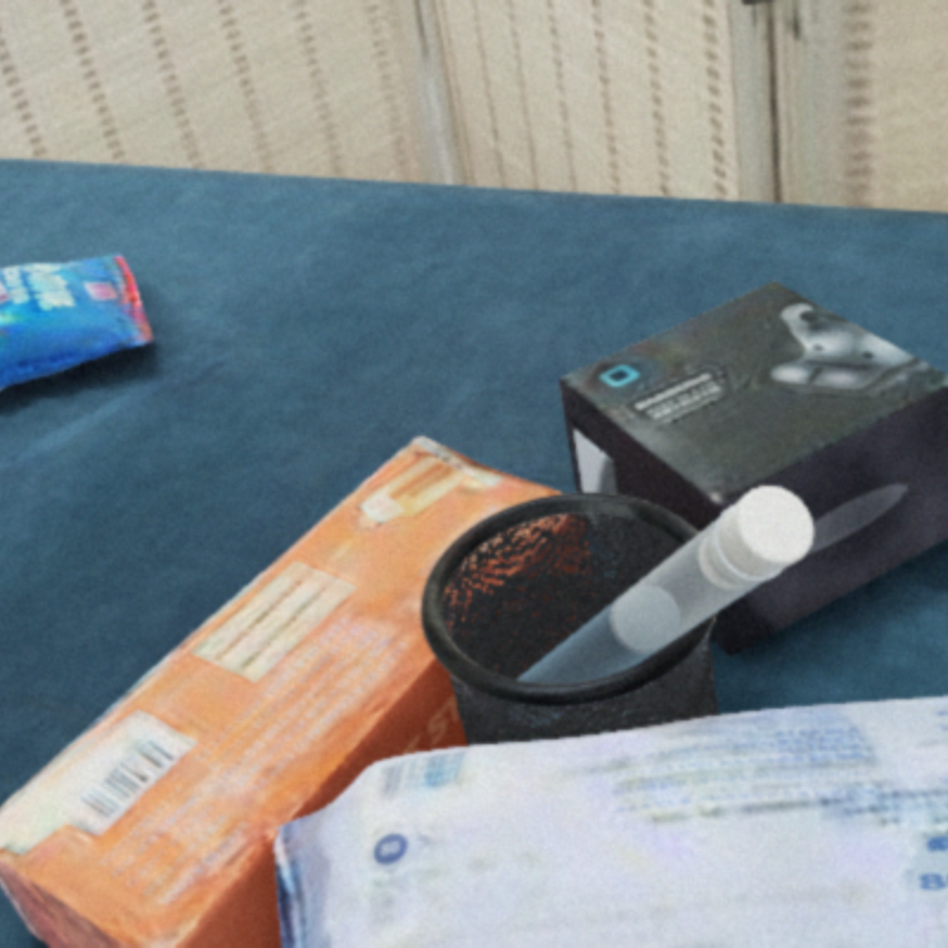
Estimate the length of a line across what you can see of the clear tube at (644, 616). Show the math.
Real size ≈ 1.8 cm
Edge pixels: (625, 592), (667, 644)
Size in the image = √((667 - 625)² + (644 - 592)²) = 67 px
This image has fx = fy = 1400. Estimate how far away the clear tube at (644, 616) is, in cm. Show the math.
Distance from the camera = focal length · real size / size in the image = 1400 · 1.8 / 67 = 37.6 cm
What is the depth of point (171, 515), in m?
0.64
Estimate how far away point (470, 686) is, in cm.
40.8
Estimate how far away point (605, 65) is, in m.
0.92
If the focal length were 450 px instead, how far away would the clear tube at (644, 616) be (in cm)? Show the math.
Distance from the camera = focal length · real size / size in the image = 450 · 1.8 / 67 = 12.1 cm
